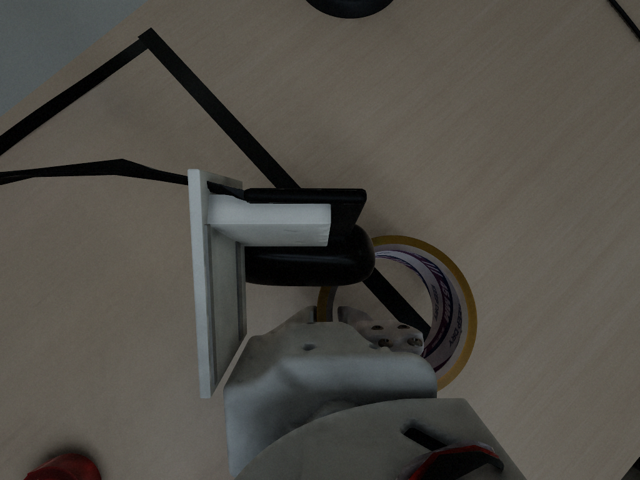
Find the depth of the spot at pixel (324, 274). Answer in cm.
11.7
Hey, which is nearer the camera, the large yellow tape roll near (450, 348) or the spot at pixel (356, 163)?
large yellow tape roll near (450, 348)
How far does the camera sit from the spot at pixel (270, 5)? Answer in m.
0.301
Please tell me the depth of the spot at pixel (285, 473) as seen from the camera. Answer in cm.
5.7
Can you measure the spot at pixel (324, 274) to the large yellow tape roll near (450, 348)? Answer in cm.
10.4
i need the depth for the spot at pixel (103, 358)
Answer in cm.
24.2
